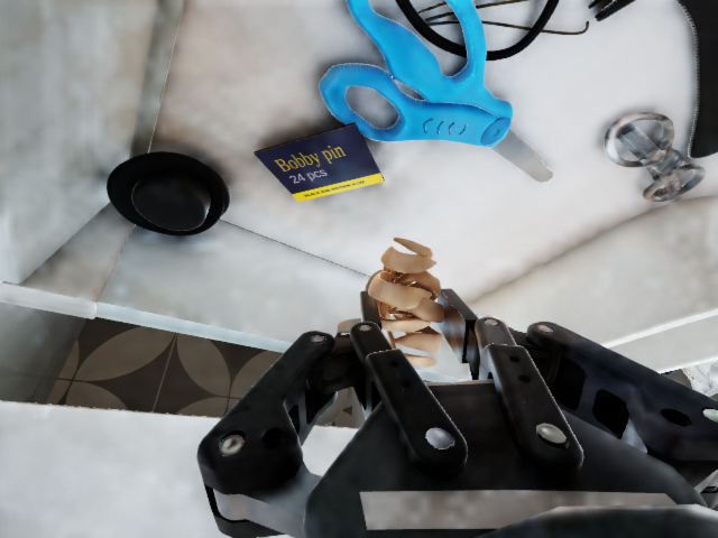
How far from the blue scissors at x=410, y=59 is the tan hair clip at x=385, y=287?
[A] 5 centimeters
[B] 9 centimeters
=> B
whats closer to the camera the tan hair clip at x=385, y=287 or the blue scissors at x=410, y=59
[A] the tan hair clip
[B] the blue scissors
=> B
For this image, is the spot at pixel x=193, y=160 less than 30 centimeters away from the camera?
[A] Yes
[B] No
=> A
